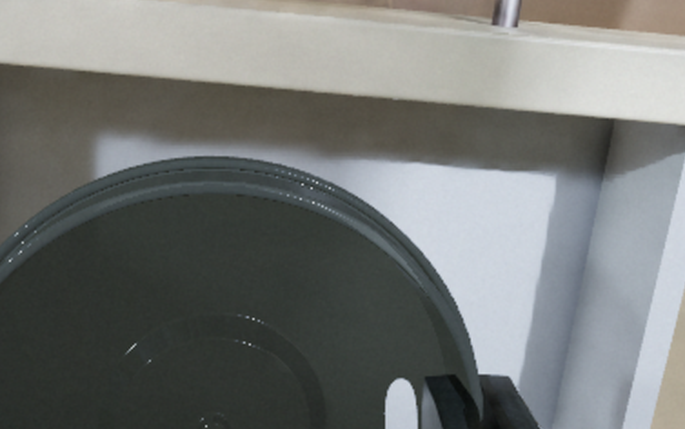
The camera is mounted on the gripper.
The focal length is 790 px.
How far away does the spot at x=206, y=64 sit from the point where this was shot?
197 millimeters
How far away does the spot at x=486, y=119 sit from the point where this was shot?
286 millimeters
How far away does the spot at x=636, y=8 sit from the point where this was shot?
996 millimeters
How far away does the spot at x=357, y=79 sit from the point where this was shot?
199 millimeters
How far away does the spot at x=575, y=166 sit from the point where this was shot?
293 millimeters
How far away does the spot at x=237, y=142 sit from the point where this was shot?
285 millimeters
how far away is the spot at x=84, y=8 from the camera in this shot
191 millimeters
The spot at x=575, y=166 to the spot at x=206, y=64, how far?
155 millimeters
